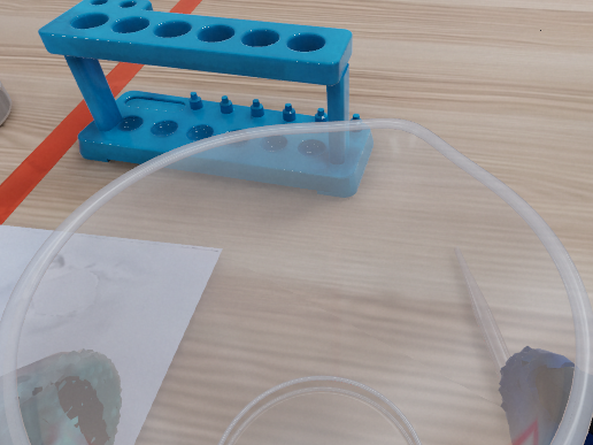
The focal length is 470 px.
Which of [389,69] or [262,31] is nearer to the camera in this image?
[262,31]

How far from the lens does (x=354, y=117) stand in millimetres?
264

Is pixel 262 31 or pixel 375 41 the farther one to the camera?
pixel 375 41

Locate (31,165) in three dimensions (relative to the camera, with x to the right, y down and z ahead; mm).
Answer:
(-150, -32, 289)

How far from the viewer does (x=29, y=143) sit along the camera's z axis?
306 mm

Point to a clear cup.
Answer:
[285,284]

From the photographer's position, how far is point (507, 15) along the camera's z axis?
15.61 inches

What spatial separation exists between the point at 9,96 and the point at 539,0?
17.05 inches

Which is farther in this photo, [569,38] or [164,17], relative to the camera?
[569,38]

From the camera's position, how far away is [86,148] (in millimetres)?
284

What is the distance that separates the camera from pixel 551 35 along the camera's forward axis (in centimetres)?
36.7

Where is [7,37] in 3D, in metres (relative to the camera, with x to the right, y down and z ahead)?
(-0.229, -0.146, 0.416)

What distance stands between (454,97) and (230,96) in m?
0.15

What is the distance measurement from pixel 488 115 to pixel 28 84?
0.32m

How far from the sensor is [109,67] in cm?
36.9

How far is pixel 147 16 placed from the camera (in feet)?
0.82

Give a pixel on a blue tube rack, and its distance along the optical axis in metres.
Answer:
(94, 29), 0.243 metres

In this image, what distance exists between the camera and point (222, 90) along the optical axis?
1.103 feet

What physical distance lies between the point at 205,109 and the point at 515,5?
11.85 inches
